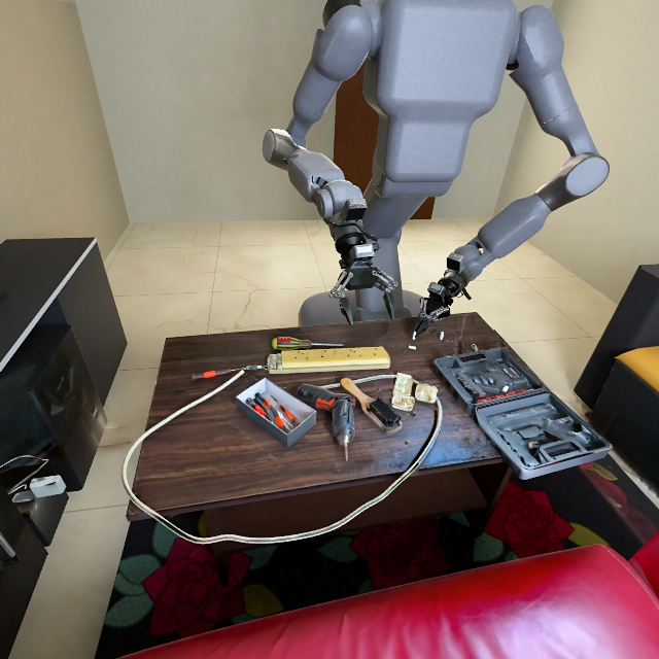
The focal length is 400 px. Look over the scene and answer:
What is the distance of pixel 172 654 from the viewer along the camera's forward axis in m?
0.569

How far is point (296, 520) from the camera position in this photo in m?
1.005

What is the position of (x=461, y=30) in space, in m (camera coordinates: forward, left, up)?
(0.843, -0.277, 0.626)

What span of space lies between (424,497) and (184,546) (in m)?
0.658

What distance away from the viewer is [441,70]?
87.9 centimetres

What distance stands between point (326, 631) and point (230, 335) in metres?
0.720

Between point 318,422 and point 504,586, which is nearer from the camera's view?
point 504,586

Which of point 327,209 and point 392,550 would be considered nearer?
point 327,209

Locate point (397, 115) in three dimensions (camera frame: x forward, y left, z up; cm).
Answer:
(93.6, -15.9, 49.6)

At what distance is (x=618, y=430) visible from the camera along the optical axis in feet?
4.576

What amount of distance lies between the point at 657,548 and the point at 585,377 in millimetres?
1057

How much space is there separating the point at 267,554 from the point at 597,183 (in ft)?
4.176

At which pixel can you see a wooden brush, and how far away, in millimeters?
[370, 405], 865 millimeters

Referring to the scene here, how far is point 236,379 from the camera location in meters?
0.960

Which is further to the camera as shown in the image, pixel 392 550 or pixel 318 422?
pixel 392 550

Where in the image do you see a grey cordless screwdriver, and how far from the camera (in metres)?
(340, 409), 0.838 metres

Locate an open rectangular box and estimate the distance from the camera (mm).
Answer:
(309, 417), 820 mm

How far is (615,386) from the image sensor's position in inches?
54.97

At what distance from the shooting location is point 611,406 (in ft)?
4.652

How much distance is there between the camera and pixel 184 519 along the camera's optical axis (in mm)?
1148

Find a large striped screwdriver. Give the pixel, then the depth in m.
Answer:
[280, 342], 1.035 m

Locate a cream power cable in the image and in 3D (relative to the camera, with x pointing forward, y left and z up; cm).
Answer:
(197, 540), at (64.8, 21.3, -33.9)
